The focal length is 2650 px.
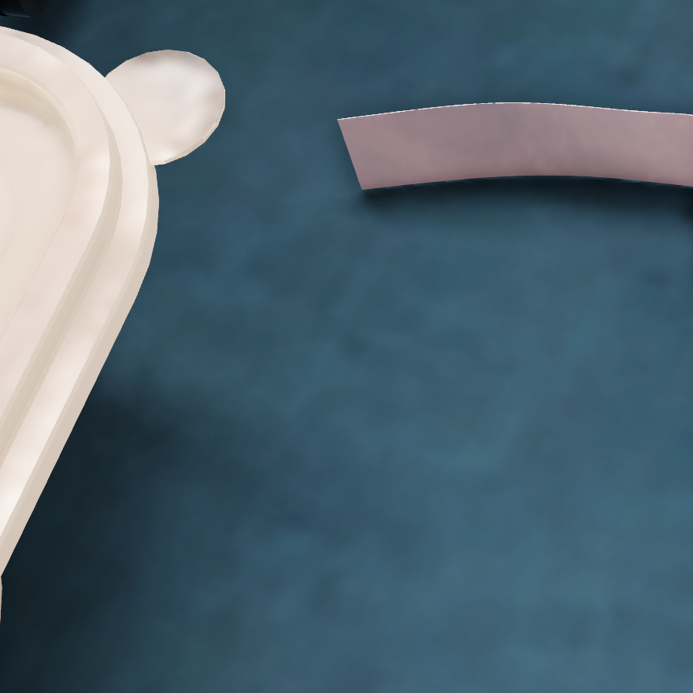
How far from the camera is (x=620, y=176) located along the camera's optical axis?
1.339ft

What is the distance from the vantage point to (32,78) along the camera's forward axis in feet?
1.165

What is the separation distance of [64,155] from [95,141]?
0.010 metres

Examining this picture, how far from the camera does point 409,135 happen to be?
1.331ft

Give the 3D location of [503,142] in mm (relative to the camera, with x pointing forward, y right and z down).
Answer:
(406, 24, -31)

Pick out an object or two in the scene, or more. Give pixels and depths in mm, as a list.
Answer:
- small pink strip [446, 151]: 409 mm

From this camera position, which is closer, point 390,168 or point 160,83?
point 160,83

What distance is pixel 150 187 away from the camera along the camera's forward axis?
0.348 m

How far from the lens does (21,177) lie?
35.5cm

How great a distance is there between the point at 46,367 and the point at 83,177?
27 mm

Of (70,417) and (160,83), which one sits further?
(160,83)

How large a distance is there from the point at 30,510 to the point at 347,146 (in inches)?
4.05

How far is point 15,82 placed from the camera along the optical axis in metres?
0.358

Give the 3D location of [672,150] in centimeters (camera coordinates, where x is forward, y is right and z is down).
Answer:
(39.8, 4.9, -3.0)

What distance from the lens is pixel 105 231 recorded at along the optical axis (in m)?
0.342

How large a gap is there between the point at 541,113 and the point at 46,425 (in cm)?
10.5

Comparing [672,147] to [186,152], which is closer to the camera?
[186,152]

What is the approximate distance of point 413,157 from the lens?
41.0 cm
